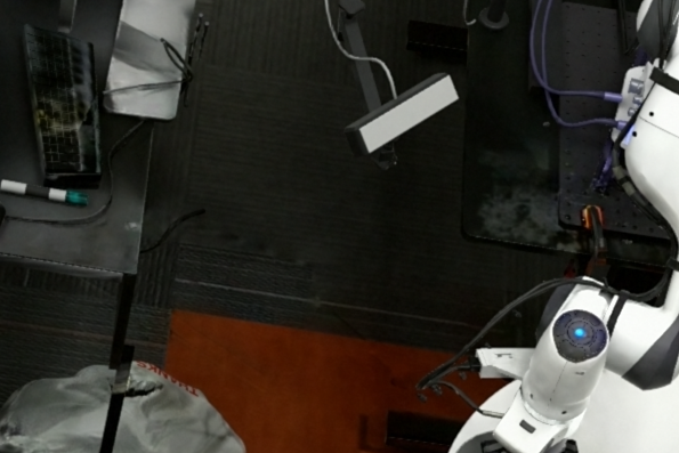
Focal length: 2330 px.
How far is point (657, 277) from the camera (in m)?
3.591
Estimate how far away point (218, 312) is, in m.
4.176
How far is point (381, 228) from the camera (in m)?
4.363
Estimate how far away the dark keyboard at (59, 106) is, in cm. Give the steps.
Physical size ≈ 9.6 cm
Opposite edges: (32, 108), (97, 104)
Size in the image = sqrt((97 - 32)^2 + (108 - 104)^2) = 65 px
Distance = focal length * physical size / size in the image = 2330 * 9.6 / 65 = 344.1 cm
